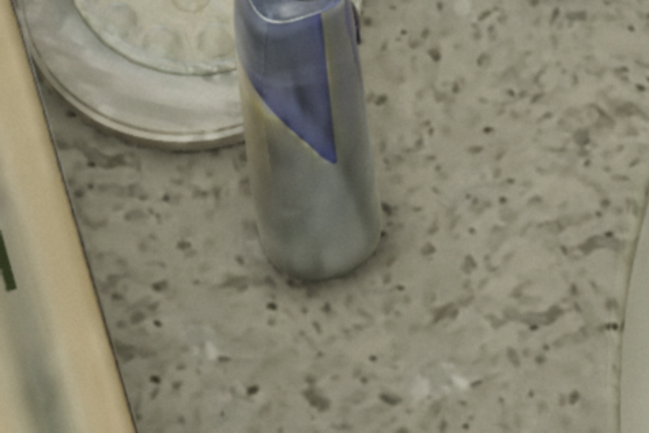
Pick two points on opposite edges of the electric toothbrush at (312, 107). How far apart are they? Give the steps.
True size ~ 2.9 cm
Edge pixels: (242, 115), (365, 101)
Size in the image = sqrt((365 - 242)**2 + (115 - 101)**2) = 124 px
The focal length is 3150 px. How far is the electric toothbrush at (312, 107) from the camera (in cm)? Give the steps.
Distance = focal length * true size / size in the image = 3150 * 2.9 / 124 = 73.7 cm
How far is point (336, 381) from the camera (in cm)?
79.2
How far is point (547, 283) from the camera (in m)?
0.805
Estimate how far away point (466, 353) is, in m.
0.796
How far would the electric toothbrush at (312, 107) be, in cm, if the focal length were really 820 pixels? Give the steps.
Distance = focal length * true size / size in the image = 820 * 2.9 / 124 = 19.2 cm
